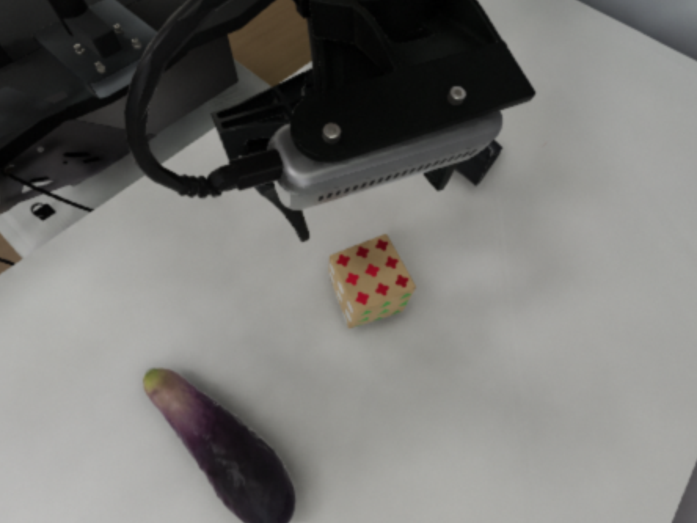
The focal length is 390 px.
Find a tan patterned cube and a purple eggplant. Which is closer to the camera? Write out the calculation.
Tan patterned cube: at (371, 274), depth: about 32.8 cm
Purple eggplant: at (197, 418), depth: about 28.8 cm
Compare the depths: 28.8 < 32.8
Closer to the camera: purple eggplant
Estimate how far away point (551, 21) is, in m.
0.588
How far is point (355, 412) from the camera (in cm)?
33.3
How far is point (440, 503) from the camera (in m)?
0.308
